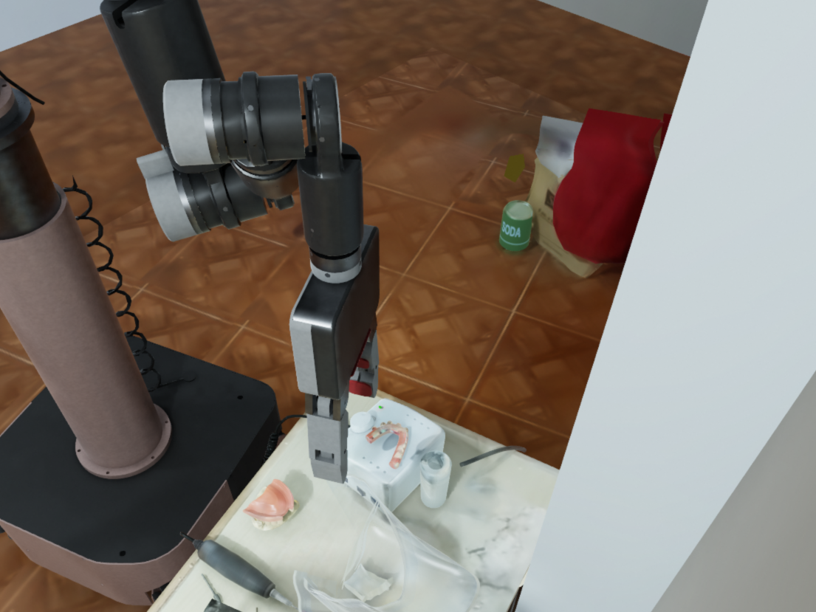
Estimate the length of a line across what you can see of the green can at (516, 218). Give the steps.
Actual size ~ 15.6 cm
Endpoints: (512, 250), (519, 200)
Apparent size = sqrt((519 - 512)**2 + (250 - 200)**2) = 50 px
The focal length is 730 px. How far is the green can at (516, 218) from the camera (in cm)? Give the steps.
Distance from the camera = focal length * actual size / apparent size = 730 * 15.6 / 50 = 227.8 cm
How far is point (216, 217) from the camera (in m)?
0.749
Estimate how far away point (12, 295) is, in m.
1.095
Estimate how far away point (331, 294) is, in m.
0.642
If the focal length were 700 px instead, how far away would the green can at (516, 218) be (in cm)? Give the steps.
Distance from the camera = focal length * actual size / apparent size = 700 * 15.6 / 50 = 218.4 cm
